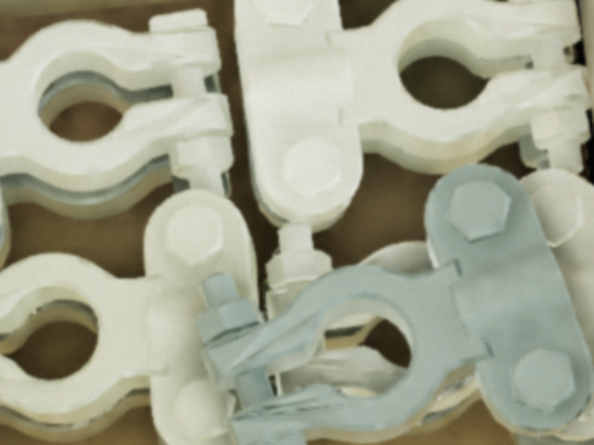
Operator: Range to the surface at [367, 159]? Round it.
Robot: 61 centimeters
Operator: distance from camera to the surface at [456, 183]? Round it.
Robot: 55 centimeters
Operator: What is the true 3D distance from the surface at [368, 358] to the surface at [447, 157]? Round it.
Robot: 4 centimeters
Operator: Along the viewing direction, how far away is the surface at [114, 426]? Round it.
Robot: 60 centimeters
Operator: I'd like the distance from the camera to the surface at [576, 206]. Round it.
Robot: 57 centimeters
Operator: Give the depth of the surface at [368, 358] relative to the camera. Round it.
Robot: 57 centimeters
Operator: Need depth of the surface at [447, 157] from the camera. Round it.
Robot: 59 centimeters
